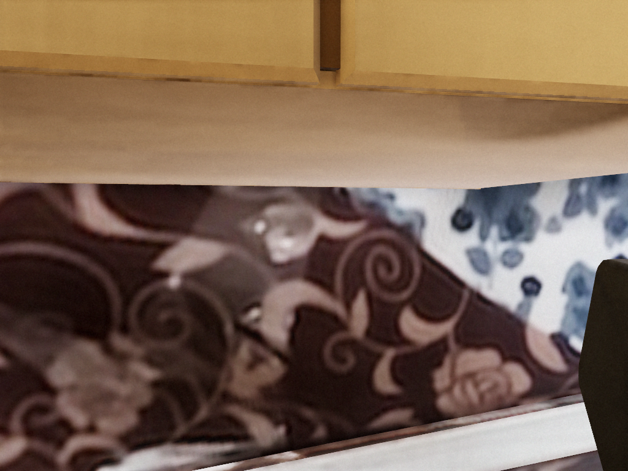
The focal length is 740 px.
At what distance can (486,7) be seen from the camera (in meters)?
0.051

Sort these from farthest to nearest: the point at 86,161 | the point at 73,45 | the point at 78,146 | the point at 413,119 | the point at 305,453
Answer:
the point at 305,453 > the point at 86,161 > the point at 78,146 > the point at 413,119 > the point at 73,45

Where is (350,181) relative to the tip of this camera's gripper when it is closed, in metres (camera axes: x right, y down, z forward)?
(0.015, -0.020, 0.085)

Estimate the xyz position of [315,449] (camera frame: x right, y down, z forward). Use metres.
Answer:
(0.000, 0.052, 0.179)

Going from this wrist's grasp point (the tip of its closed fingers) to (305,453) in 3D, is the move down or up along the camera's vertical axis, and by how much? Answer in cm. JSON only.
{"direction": "down", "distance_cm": 4.4}

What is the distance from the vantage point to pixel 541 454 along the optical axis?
7.47 inches

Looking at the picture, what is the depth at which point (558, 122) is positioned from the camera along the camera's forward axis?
0.223ft

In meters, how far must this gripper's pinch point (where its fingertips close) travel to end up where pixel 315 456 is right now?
0.109

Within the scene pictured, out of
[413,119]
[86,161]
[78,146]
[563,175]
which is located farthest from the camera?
[563,175]

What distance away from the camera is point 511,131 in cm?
7.4

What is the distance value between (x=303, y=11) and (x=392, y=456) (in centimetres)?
14.9

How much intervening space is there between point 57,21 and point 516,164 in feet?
0.273

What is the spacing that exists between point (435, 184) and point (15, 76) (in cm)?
13.2

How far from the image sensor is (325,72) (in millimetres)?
50

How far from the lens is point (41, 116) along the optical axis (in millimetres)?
64

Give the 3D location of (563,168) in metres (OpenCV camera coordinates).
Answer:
(0.041, -0.011, 0.122)

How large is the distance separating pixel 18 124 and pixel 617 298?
0.057 metres

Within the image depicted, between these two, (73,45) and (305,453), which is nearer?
(73,45)

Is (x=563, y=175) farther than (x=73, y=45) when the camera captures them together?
Yes

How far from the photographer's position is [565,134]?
0.250 feet

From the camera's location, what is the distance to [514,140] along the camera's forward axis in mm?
82

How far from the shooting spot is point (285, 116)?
6.4 cm

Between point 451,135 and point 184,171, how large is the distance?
0.063m

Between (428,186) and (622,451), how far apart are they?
11.7cm

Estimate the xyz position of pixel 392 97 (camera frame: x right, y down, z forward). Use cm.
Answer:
(0.6, -1.0, 5.5)

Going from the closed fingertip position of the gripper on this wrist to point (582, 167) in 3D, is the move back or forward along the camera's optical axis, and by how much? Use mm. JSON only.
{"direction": "forward", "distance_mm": 46}

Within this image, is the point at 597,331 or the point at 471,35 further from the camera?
the point at 597,331
